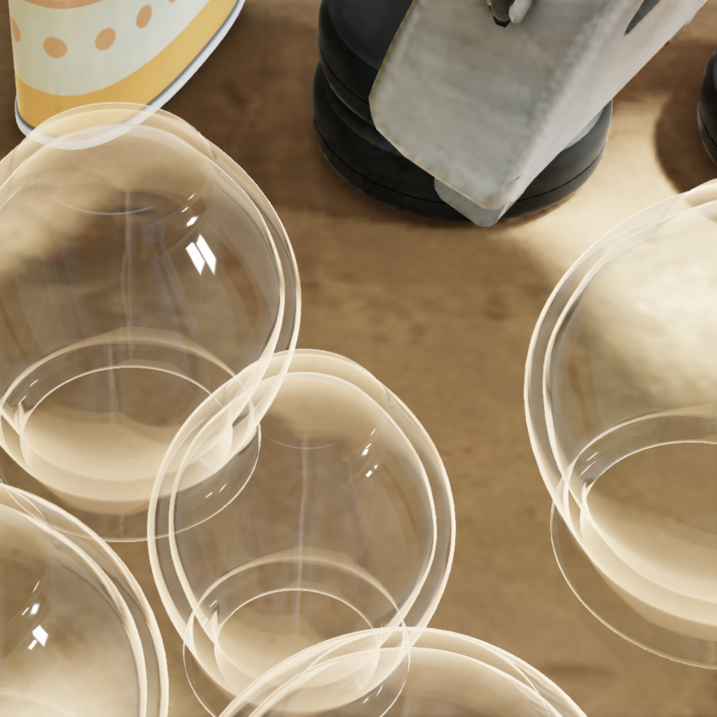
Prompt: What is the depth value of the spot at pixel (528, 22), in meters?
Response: 0.390 metres.

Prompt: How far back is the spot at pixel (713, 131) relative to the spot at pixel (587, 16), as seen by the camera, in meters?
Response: 0.161 metres.

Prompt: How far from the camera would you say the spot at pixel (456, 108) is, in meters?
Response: 0.408 metres.

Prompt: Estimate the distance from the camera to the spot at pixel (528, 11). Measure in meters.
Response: 0.389 metres.

